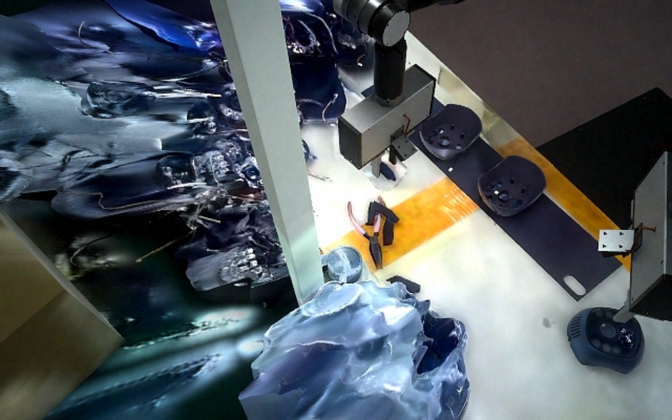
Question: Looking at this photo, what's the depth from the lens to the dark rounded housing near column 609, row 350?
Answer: About 767 mm.

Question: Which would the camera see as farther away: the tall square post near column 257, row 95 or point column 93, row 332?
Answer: Point column 93, row 332.

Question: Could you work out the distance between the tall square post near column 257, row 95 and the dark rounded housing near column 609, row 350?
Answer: About 610 mm.

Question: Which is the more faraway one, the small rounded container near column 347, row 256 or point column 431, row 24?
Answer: Point column 431, row 24.

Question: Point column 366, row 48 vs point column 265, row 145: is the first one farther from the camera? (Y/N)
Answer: Y.

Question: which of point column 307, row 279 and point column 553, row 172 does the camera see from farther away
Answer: Point column 553, row 172.

